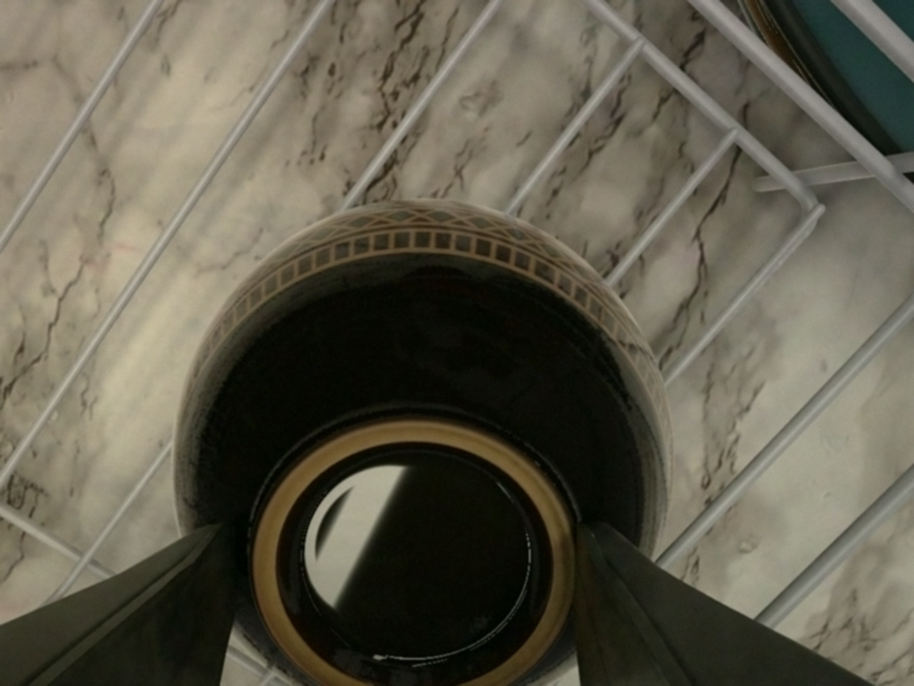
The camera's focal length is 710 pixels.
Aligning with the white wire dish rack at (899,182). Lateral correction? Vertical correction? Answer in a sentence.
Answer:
0.095 metres to the right and 0.076 metres up should do it.
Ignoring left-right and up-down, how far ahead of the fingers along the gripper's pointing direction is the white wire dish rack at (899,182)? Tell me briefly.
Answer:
Roughly 0.023 metres ahead of the tips.
